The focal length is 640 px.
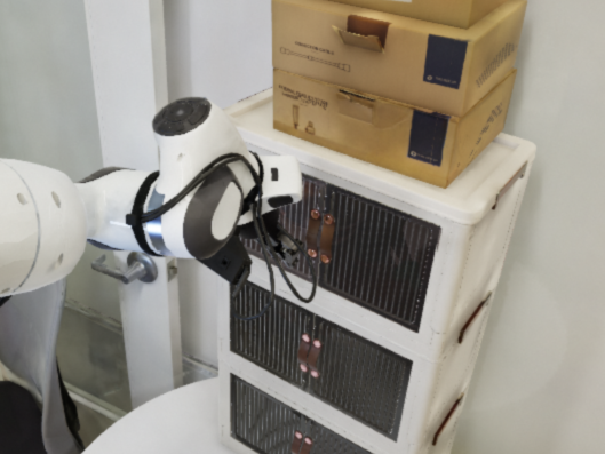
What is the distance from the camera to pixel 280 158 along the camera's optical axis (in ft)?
2.765

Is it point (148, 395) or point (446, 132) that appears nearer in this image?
point (446, 132)

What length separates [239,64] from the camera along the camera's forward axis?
1392mm

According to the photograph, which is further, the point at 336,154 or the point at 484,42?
the point at 336,154

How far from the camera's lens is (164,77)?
1.379 m

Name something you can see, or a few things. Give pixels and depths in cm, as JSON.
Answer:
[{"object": "brown cardboard box", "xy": [415, 140], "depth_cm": 91.7}, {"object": "cabinet tier", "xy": [388, 417], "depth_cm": 114.9}]

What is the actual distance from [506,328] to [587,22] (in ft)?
2.112

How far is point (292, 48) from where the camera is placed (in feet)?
3.184

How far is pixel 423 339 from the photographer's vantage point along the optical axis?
1.009 m

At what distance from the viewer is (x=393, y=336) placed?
104.5 cm

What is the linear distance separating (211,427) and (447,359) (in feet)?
2.380

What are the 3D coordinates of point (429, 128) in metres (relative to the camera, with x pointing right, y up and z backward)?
(0.178, 0.138, -0.896)

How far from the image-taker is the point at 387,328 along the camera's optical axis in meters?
1.046

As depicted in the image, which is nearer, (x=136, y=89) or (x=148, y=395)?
(x=136, y=89)

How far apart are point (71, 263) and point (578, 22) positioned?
876 mm

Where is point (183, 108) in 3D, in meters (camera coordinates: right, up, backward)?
(-0.132, 0.133, -0.727)

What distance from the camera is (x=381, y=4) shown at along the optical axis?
0.904m

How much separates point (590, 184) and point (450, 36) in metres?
0.469
